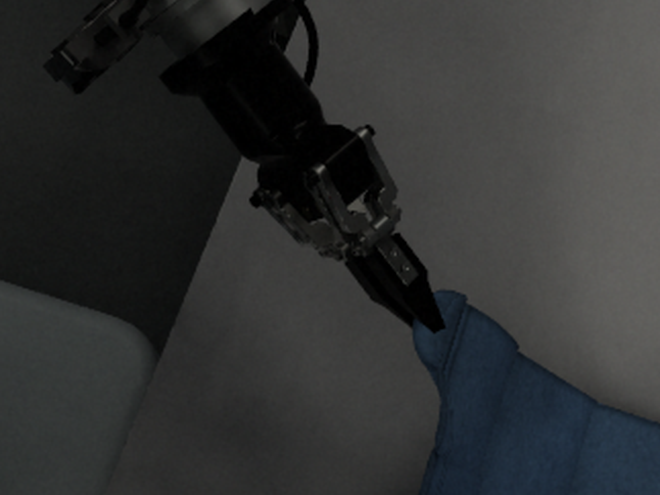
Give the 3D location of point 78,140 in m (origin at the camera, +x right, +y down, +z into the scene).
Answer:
(-0.272, -0.116, 1.982)

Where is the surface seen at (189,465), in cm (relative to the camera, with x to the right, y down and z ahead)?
(-8.6, 13.3, 111.6)

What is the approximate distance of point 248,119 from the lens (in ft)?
3.053

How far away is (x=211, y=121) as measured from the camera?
6.491 ft

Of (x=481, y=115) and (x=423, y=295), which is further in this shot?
(x=481, y=115)

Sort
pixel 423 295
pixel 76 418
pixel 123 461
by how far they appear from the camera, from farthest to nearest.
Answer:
pixel 76 418 → pixel 123 461 → pixel 423 295

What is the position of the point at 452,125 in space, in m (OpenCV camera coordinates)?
(0.078, -0.077, 1.166)

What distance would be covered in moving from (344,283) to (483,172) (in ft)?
0.370

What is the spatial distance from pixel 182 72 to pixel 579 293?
0.331m

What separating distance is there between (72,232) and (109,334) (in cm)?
33.4

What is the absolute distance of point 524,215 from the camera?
114.7cm

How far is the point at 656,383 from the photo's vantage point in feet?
3.650

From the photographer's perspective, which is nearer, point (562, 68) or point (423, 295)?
point (423, 295)

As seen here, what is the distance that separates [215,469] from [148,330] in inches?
32.07

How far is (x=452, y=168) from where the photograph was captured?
115.8 centimetres

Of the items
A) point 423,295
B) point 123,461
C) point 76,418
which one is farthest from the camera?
point 76,418

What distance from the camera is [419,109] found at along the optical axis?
1.171 metres

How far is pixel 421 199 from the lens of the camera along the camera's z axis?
1.154 meters

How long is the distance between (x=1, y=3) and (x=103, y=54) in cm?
117.7

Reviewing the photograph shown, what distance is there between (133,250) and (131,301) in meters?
0.056

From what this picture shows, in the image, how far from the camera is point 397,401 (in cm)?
111.9

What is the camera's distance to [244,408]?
1123 millimetres

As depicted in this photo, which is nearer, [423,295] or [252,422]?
[423,295]
